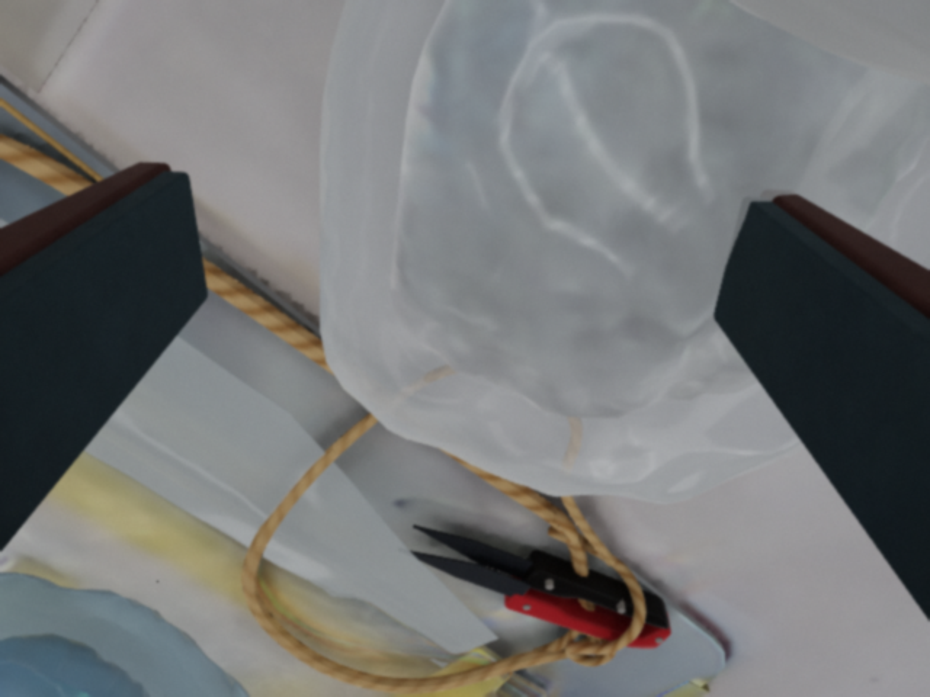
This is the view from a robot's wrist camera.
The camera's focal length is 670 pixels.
what in-plane offset gets the end effector aligned with the tan cord at (583, 655) in the wrist cam view
Answer in centimeters.
right: 4.3 / down: 18.4

what sideways move puts the gripper in line with the spot at pixel (159, 572), in centimeters?
left: 10.3

How far apart sideways are the gripper tips and the spot at pixel (278, 603), and in what direction, in centimeters?
left: 6.5

After a 10 cm push forward along its pointing axis, is the end effector still shy of the tan cord at (583, 655)? (Y/N)
N

Shift the hand to face the spot at pixel (329, 635): how much over and up or down, in centimeters?
left: 4.9 / down: 17.1

